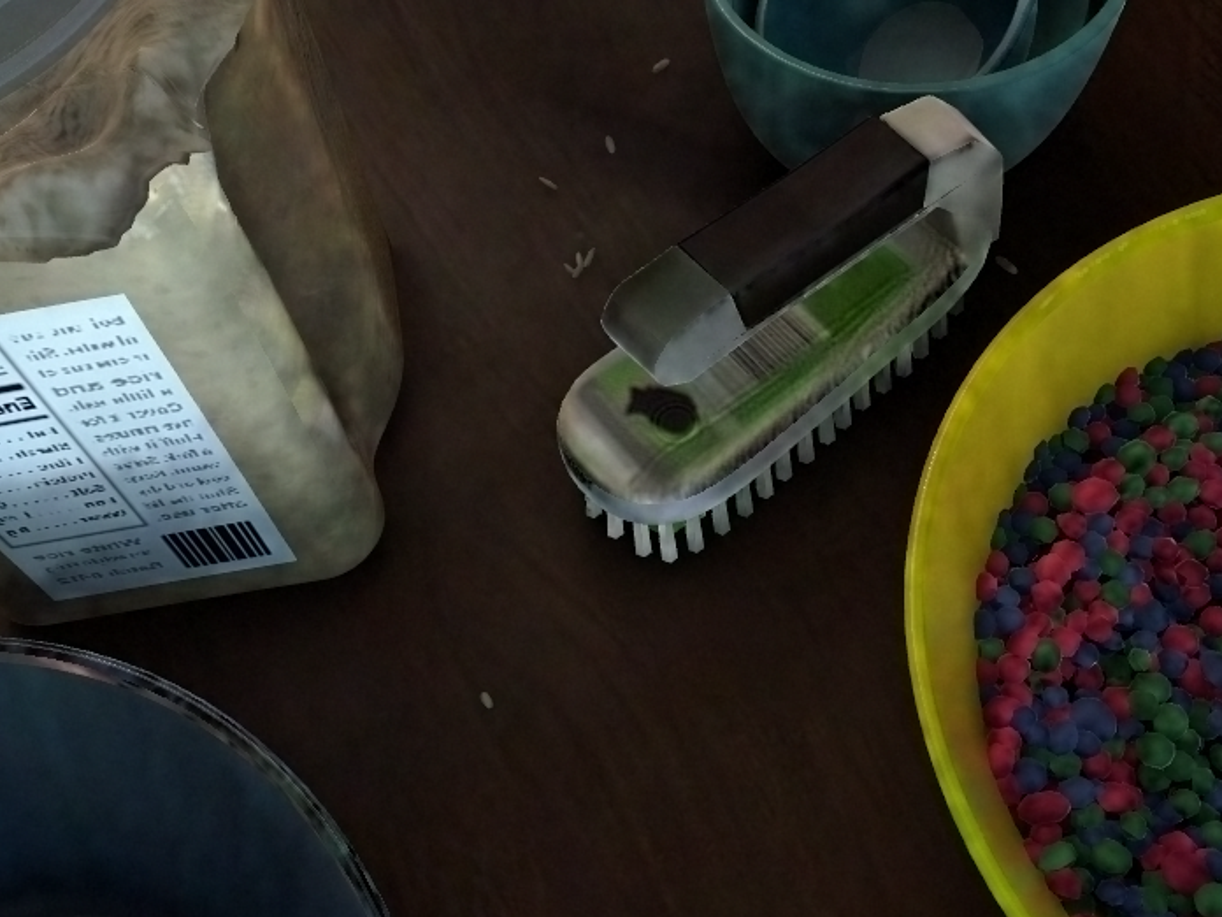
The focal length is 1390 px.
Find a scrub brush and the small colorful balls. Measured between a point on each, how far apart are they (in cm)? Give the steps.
Scrub brush: pixel (754, 324), depth ≈ 25.7 cm
Small colorful balls: pixel (1136, 555), depth ≈ 24.3 cm
Difference in the image plane ≈ 7.8 cm
Depth difference = 25.7 - 24.3 = 1.4 cm
Straight-line distance = sqrt(difference in the image plane^2 + depth difference^2) = sqrt(7.8^2 + 1.4^2) = 7.9 cm
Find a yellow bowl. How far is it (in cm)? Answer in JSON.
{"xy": [1214, 250], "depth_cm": 24.9}
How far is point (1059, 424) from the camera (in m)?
0.254
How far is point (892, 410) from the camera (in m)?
0.306
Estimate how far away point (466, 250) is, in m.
0.338
